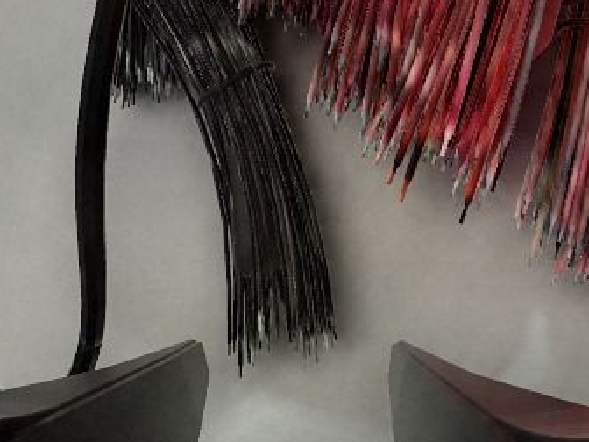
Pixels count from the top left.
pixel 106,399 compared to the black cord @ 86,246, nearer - pixel 106,399
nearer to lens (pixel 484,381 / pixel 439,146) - pixel 484,381
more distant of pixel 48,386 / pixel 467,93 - pixel 467,93
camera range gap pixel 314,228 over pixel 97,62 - 1.8 inches
